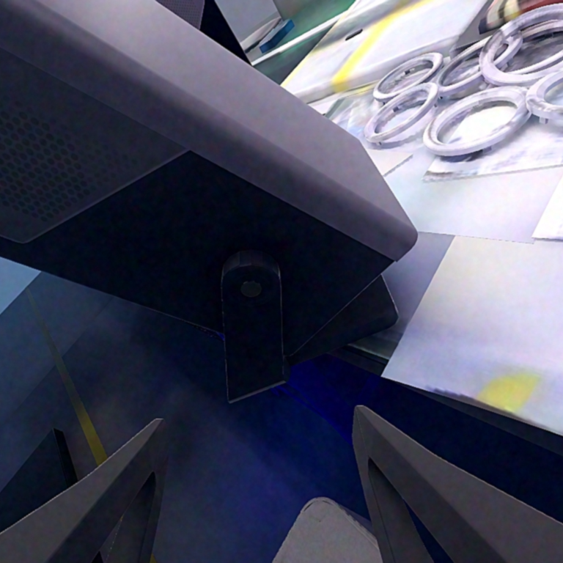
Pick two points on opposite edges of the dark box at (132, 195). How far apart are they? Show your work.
Real span ≈ 16.5 cm
Edge pixels: (82, 285), (218, 43)
Span in pixels = √((218 - 82)² + (285 - 43)²) = 278 px
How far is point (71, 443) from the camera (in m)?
1.674
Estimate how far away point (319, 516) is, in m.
0.620
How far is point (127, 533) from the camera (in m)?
0.088
